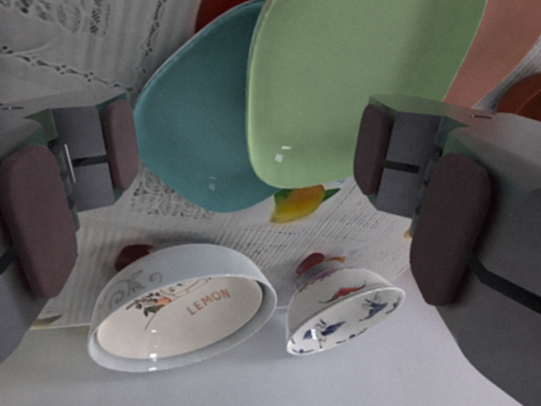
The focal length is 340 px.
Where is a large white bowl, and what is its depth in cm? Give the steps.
Pixel: (193, 263)
Edge pixels: (89, 332), (266, 279)
Size in the image = √((266 - 89)² + (332 - 279)²) = 185 px
Actual size ≈ 16.8 cm
Depth = focal length · actual size / size in the image = 340 · 16.8 / 185 = 30.9 cm
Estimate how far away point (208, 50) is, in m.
0.215
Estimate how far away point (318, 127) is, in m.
0.253
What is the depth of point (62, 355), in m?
0.412
